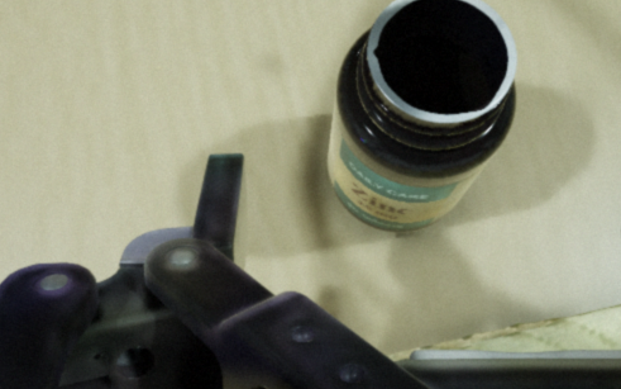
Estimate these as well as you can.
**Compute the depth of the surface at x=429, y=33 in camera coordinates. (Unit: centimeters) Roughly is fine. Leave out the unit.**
20

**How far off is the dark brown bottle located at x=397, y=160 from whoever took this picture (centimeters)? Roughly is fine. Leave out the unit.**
19

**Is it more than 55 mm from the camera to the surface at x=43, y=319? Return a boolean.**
true

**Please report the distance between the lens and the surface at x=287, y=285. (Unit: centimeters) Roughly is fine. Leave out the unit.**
24

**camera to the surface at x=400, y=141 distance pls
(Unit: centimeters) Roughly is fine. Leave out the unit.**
18

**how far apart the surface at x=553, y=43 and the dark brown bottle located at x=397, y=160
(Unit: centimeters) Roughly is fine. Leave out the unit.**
12

